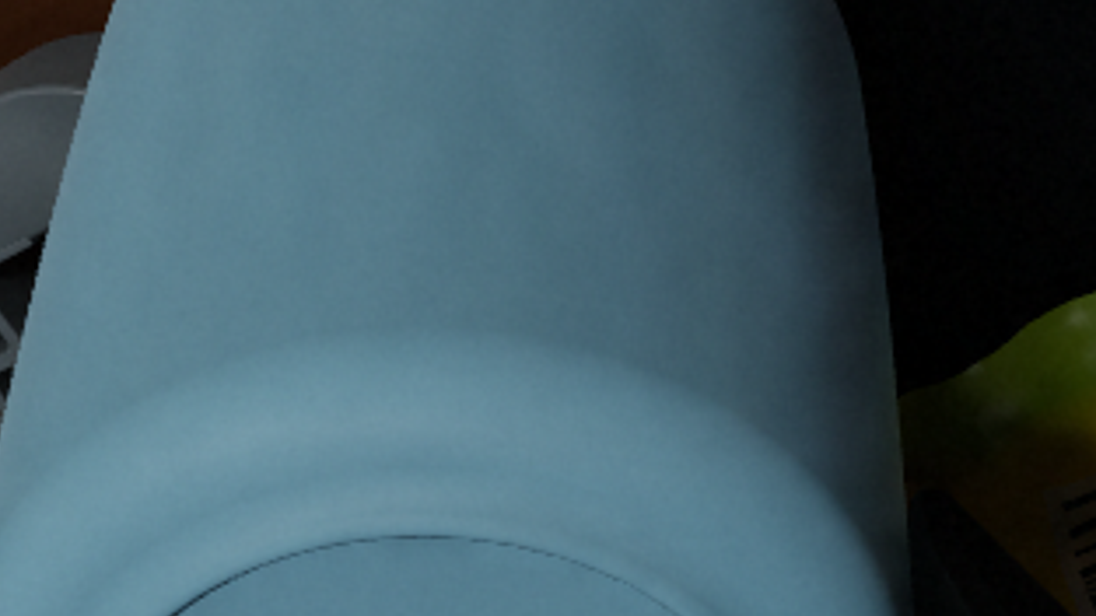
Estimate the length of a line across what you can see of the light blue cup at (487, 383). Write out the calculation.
True size ≈ 5.5 cm
Endpoints: (11, 383), (896, 383)
Size in pixels = 896 - 11 = 885 px
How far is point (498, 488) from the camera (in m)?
0.095
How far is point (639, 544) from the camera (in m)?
0.097
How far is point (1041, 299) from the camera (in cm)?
23.3
